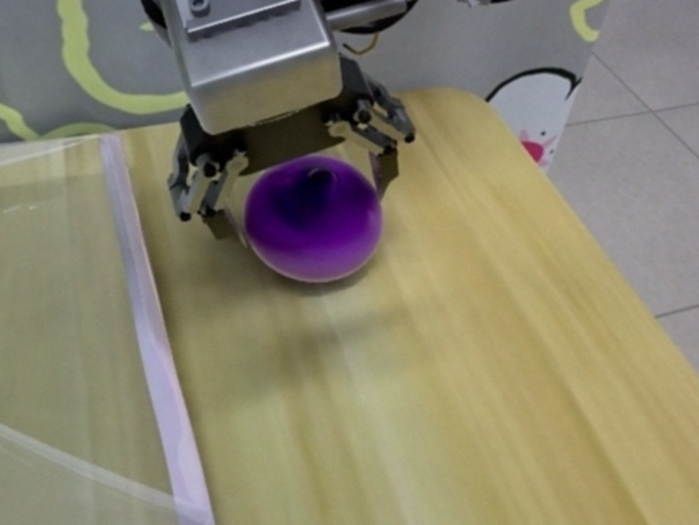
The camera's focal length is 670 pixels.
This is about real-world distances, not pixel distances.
Next, the distance between the point at (574, 400) and the point at (477, 482).
7.7 centimeters
What depth does the camera see the point at (574, 400) at?
37.4 centimeters
How much distance separates the camera from the point at (429, 321)?
40.0 centimeters
Depth of the point at (568, 320) from the viewer?
40.9 centimeters
Does the point at (642, 448) sit beyond the 20 centimeters mark from the camera?
yep
